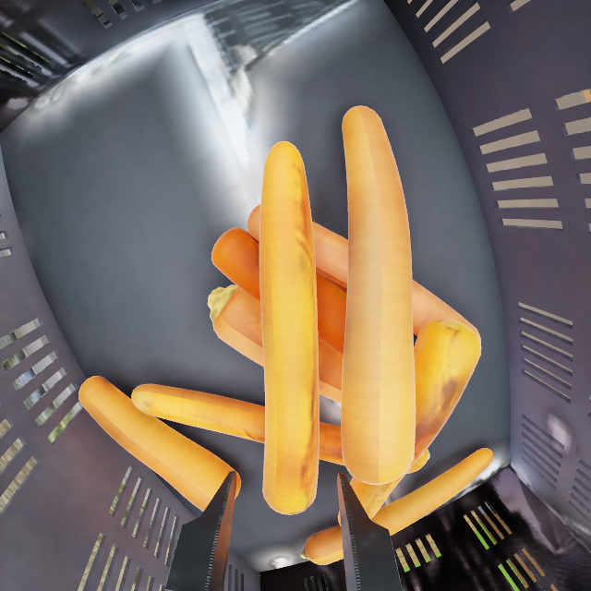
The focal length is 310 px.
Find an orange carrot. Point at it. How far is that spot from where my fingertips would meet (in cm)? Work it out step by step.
Where the fingertips would meet: pixel (286, 475), depth ≈ 11.3 cm
Orange carrot: pixel (300, 394), depth ≈ 14.8 cm
Forward = object depth - fingertip depth = 14.8 - 11.3 = 3.5 cm
Right of the fingertips ≈ 0.6 cm
Down from the fingertips ≈ -2.6 cm
Distance = √(forward² + right² + down²) = √(3.5² + 0.6² + (-2.6)²) = 4.4 cm
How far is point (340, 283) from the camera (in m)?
0.18
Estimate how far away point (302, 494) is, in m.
0.17
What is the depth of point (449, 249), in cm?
20.7
